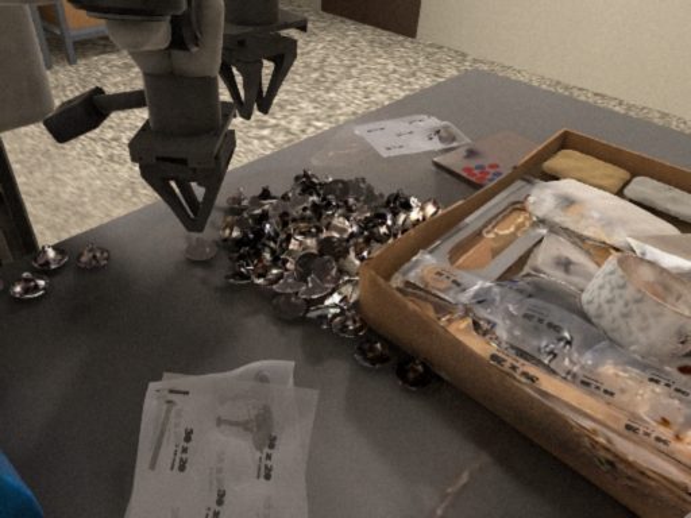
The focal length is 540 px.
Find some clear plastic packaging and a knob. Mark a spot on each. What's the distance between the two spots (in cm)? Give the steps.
Clear plastic packaging: at (558, 313), depth ≈ 39.9 cm
Knob: at (197, 246), depth ≈ 51.5 cm
Offset across the image ≈ 30.5 cm
Depth offset = 51.5 − 39.9 = 11.6 cm
Total distance = √(offset across the image² + depth offset²) = √(30.5² + 11.6²) = 32.6 cm
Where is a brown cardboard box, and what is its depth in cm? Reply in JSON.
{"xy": [643, 491], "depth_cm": 32.3}
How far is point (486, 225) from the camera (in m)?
0.54
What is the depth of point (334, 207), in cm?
57.3
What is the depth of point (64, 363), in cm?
41.1
